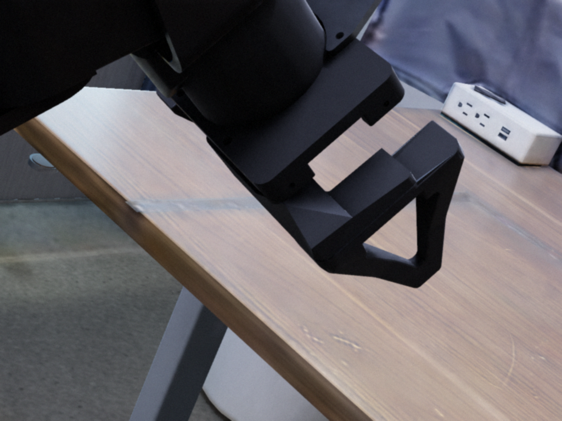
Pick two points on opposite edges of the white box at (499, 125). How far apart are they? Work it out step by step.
Real size ≈ 15.5 cm
Endpoints: (449, 93), (552, 158)
Size in the image = √((552 − 449)² + (158 − 93)²) = 122 px
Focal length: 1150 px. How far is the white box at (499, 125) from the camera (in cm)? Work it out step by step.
Distance = focal length × real size ÷ size in the image = 1150 × 15.5 ÷ 122 = 146.1 cm
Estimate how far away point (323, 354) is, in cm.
78.7
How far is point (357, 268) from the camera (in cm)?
42.6
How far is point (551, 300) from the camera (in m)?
1.04
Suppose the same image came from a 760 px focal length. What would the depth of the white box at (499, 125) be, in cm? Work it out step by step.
Distance = focal length × real size ÷ size in the image = 760 × 15.5 ÷ 122 = 96.6 cm
